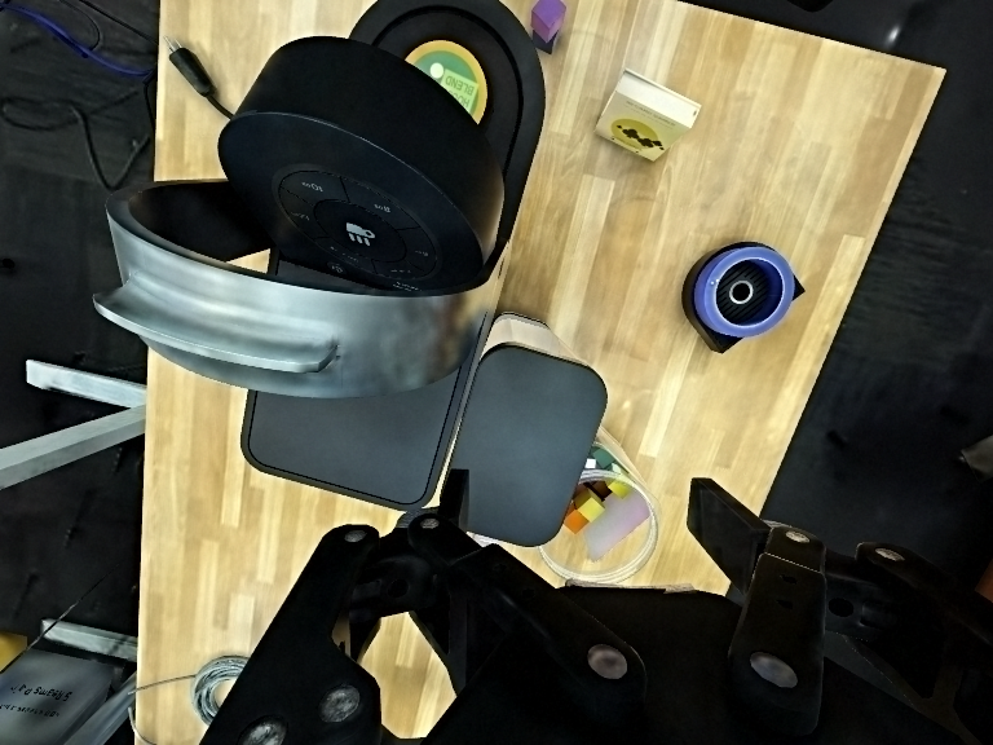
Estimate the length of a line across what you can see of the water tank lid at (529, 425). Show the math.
True span: about 12.0 cm
Edges: (496, 539), (551, 352)
Span in the image = sqrt((551 - 496)^2 + (539 - 352)^2) = 195 px
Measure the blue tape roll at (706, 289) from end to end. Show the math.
True span: about 10.3 cm
Edges: (744, 247), (744, 337)
Span in the image = 337 - 247 = 90 px
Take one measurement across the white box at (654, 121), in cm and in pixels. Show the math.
True span: about 8.2 cm
Edges: (609, 99), (681, 135)
Span in the image = sqrt((681 - 609)^2 + (135 - 99)^2) = 80 px
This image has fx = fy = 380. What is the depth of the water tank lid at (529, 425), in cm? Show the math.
Distance = focal length * true span / span in the image = 380 * 12.0 / 195 = 23.4 cm
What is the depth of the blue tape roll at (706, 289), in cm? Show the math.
Distance = focal length * true span / span in the image = 380 * 10.3 / 90 = 43.5 cm
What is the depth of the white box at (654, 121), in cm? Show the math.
Distance = focal length * true span / span in the image = 380 * 8.2 / 80 = 38.9 cm
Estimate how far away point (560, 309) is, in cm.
51.0
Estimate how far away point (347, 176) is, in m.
0.133
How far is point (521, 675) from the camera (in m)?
0.065
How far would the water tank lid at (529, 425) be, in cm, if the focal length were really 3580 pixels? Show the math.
Distance = focal length * true span / span in the image = 3580 * 12.0 / 195 = 220.3 cm
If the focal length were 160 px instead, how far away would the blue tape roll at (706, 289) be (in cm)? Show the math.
Distance = focal length * true span / span in the image = 160 * 10.3 / 90 = 18.3 cm
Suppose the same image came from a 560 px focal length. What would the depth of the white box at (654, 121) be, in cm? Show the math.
Distance = focal length * true span / span in the image = 560 * 8.2 / 80 = 57.4 cm
